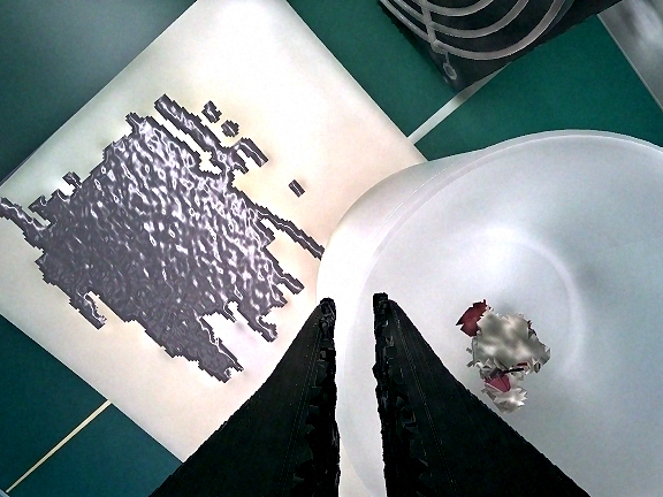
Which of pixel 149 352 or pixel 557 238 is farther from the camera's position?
pixel 149 352

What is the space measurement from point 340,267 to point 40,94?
137 mm

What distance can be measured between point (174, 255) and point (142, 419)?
0.07m

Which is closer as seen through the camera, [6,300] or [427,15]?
[427,15]

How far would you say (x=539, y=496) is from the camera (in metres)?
0.04

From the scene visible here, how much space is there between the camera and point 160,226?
169 mm

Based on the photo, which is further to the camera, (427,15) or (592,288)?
(427,15)

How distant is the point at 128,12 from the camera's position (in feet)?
0.53

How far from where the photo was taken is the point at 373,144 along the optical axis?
17.4 cm

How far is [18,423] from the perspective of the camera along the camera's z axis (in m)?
0.18

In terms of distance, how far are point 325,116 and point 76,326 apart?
0.405ft

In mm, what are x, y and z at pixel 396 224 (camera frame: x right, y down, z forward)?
(11, -4, 77)

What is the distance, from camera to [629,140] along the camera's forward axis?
0.08 metres

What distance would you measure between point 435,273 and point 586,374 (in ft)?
0.15

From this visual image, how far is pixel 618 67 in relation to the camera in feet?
0.59

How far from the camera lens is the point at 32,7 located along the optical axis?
15.9 cm

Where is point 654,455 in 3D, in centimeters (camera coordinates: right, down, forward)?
(7.1, 4.6, 9.6)
